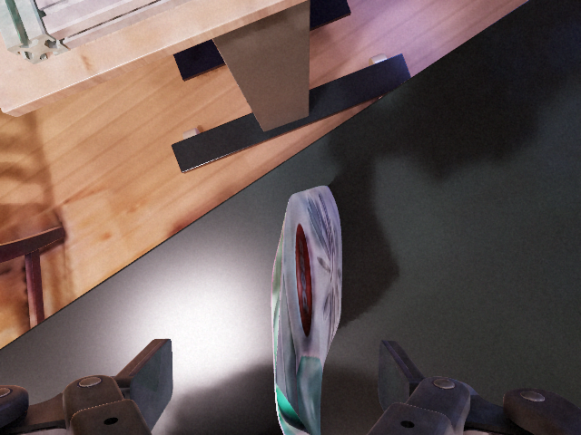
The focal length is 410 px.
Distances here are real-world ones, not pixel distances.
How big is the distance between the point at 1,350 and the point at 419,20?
117.1cm

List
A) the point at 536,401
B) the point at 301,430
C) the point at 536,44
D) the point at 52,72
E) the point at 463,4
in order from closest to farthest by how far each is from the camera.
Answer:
1. the point at 536,401
2. the point at 301,430
3. the point at 536,44
4. the point at 52,72
5. the point at 463,4

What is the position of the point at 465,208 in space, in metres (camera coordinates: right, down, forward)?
(0.161, -0.008, 0.373)

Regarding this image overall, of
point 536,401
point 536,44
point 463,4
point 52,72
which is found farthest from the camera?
point 463,4

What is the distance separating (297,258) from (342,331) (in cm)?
18.3

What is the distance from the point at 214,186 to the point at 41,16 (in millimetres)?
784

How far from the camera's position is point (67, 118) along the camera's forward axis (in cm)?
115.6

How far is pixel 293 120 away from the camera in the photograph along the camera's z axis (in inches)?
40.50

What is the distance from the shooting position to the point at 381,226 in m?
0.376

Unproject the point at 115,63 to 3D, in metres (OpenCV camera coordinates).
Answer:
(-0.170, -0.150, 0.395)

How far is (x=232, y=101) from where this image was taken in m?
1.137

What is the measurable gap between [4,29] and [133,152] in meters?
0.813

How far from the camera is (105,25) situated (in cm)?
37.9

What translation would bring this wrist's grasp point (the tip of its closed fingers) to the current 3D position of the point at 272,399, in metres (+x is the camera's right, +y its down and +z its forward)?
(-0.011, 0.119, 0.229)

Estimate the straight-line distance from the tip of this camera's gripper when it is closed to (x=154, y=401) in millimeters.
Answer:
46

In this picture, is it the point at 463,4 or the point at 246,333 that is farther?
the point at 463,4

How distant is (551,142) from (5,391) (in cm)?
42.3

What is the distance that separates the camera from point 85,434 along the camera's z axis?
0.070m

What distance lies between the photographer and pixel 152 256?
385 millimetres

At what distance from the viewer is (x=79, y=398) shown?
0.091m

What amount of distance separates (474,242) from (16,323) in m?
1.280

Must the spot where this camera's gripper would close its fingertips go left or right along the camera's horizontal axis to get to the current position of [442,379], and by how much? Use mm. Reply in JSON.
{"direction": "right", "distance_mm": 43}

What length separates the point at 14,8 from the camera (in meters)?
0.370

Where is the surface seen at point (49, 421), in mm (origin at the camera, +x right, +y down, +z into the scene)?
(-55, 47, 92)

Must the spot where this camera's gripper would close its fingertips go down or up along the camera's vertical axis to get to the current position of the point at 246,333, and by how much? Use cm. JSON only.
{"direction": "down", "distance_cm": 5.7}

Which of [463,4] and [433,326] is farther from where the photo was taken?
[463,4]

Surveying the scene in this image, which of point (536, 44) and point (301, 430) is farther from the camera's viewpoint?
point (536, 44)
